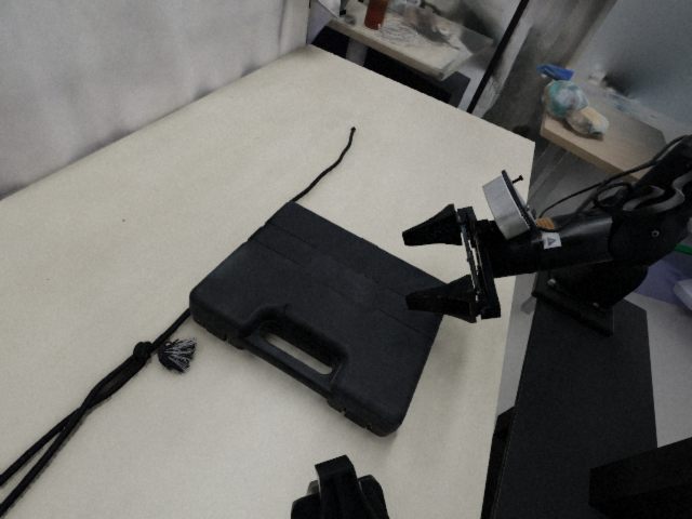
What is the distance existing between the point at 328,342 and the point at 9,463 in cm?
30.1

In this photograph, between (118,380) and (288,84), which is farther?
(288,84)

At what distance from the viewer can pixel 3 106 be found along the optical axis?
1.480 feet

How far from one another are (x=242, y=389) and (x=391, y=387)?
0.16 meters

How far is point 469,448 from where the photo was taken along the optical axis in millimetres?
423

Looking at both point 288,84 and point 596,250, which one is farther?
point 288,84

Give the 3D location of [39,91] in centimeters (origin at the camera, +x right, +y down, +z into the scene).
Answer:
(-39.8, -21.8, 48.0)

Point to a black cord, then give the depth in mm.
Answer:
(175,360), 402 mm

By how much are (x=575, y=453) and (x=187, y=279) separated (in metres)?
0.52

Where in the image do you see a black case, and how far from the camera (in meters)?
(289, 275), 0.450 meters

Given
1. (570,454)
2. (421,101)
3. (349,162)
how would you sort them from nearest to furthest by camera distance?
(570,454)
(349,162)
(421,101)

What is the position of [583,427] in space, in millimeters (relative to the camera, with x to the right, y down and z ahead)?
(293, 207, 456)

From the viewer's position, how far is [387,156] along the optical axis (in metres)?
0.79

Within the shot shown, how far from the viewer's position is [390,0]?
1.48 meters

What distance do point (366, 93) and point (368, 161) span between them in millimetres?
305

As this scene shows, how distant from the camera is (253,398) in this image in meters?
0.41

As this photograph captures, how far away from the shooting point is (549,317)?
0.57m

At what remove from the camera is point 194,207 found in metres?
0.57

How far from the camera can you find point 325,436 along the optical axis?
39.7 cm
